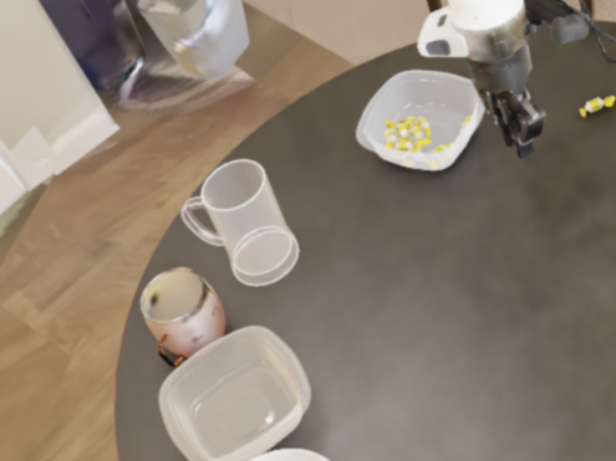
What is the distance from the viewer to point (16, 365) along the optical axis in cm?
246.4

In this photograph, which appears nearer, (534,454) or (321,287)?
(534,454)

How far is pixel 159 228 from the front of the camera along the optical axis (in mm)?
2621

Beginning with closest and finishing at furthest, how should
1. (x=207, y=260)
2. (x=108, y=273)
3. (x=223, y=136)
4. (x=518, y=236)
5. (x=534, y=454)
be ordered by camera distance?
(x=534, y=454) < (x=518, y=236) < (x=207, y=260) < (x=108, y=273) < (x=223, y=136)

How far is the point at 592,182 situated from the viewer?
4.446 ft

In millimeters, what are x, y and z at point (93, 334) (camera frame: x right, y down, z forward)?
(-512, 250, 2454)

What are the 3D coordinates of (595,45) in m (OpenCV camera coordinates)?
(0.437, -0.282, 1.519)

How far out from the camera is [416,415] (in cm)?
121.0

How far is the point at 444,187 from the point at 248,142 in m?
0.347

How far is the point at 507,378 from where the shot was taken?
3.955 ft

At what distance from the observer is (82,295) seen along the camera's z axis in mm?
2549

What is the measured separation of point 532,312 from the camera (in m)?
1.253

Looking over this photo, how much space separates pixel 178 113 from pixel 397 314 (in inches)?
67.39

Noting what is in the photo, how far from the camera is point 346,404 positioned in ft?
4.097

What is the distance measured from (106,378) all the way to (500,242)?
1292mm

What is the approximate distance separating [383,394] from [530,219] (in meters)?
0.317

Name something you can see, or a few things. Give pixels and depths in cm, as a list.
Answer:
- clear glass mug (245, 214): 130.6 cm
- clear lunchbox (452, 102): 151.3 cm
- empty clear plastic container (263, 395): 129.2 cm
- copper mug (184, 307): 139.6 cm

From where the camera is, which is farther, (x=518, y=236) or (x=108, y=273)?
(x=108, y=273)
